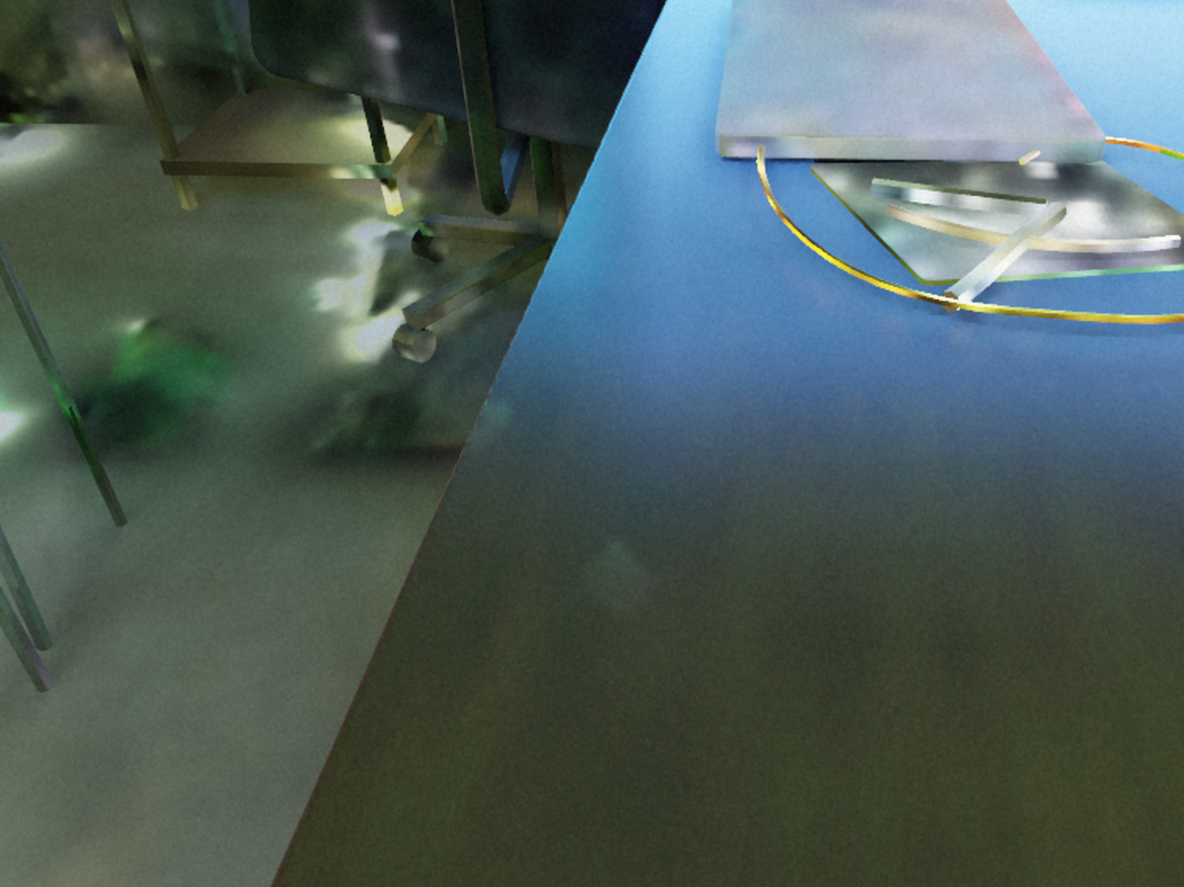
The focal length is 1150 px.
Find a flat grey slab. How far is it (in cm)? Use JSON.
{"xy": [908, 101], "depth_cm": 66.6}
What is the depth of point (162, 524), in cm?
152.6
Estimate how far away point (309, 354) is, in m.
1.861
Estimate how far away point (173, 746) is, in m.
1.228
